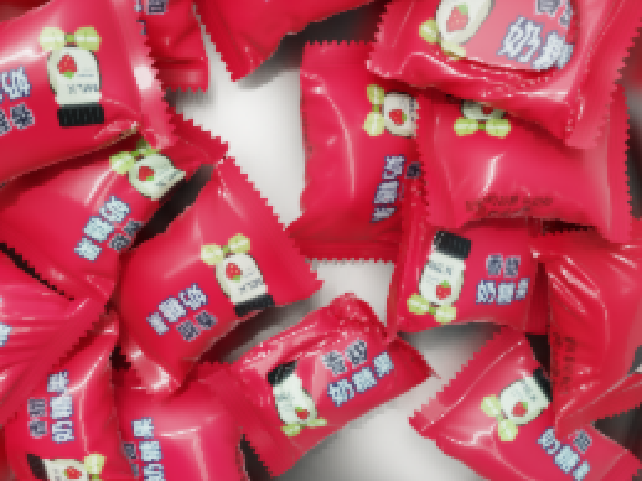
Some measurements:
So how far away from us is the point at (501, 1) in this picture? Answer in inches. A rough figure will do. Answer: Around 5 in
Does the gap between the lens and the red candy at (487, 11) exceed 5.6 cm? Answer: Yes
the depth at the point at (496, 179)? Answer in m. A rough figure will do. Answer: Around 0.14 m
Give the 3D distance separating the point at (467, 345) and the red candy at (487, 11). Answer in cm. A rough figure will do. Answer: Around 7 cm
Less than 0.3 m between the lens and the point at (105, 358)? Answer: Yes
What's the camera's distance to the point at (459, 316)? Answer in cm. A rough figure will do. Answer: Around 15 cm
